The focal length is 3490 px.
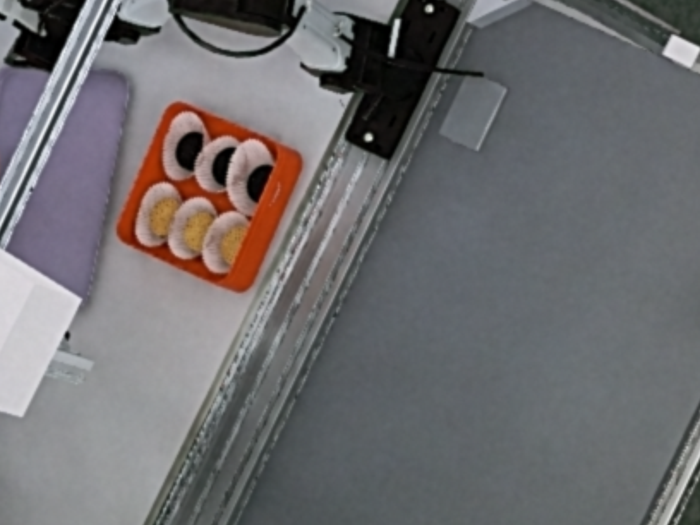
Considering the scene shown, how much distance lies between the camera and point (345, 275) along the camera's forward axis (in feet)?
13.641

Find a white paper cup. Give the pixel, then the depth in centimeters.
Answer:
(258, 156), 425.4 centimeters

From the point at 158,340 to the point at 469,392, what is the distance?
441mm

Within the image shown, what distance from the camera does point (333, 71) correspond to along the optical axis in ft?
13.260

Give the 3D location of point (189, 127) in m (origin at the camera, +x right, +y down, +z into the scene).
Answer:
(-0.198, -0.167, 4.320)

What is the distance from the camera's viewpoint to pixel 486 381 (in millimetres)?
4057

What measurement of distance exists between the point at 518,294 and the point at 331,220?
0.265 meters

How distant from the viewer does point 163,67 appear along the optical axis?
4376 millimetres

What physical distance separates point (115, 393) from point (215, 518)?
22.9 cm

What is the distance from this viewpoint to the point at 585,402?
3.983 m

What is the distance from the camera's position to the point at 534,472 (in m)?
3.999

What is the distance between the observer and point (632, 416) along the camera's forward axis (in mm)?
3948

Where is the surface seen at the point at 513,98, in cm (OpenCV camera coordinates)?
(19.3, -19.3, 411.8)

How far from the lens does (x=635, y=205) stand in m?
4.002

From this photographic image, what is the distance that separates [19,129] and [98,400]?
15.37 inches
